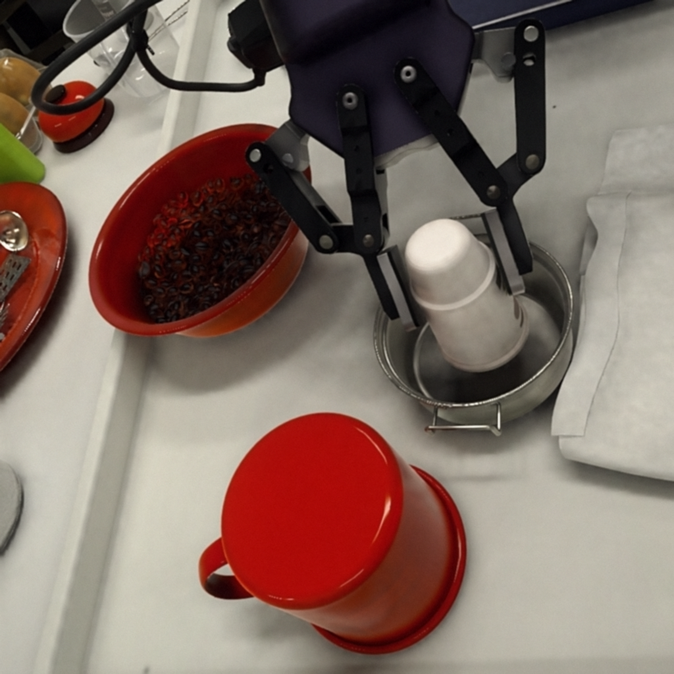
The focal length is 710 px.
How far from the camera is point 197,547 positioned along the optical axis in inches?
15.29

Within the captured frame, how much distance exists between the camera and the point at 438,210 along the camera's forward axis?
0.44 metres

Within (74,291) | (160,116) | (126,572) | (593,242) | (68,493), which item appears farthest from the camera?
(160,116)

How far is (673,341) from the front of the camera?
31.2 cm

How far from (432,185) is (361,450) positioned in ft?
0.75

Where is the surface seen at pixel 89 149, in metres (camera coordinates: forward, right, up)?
(0.669, -0.233, 0.177)

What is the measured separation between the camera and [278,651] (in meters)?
0.34

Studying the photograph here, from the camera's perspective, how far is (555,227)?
399 millimetres

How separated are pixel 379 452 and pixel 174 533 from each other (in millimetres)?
174

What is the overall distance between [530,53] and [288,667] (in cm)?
28.9

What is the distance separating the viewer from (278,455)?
0.30 meters

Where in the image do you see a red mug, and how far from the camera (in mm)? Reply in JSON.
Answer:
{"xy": [324, 507], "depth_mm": 277}

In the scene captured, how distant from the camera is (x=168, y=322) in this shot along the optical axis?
0.44m

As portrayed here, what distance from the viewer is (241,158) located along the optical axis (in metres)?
0.49

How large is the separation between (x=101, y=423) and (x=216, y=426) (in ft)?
0.23

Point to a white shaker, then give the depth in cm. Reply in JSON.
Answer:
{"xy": [477, 329], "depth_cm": 31.2}

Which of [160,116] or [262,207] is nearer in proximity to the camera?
[262,207]

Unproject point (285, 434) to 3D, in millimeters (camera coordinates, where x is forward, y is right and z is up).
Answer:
(302, -22, -41)

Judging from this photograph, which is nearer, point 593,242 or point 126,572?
point 593,242
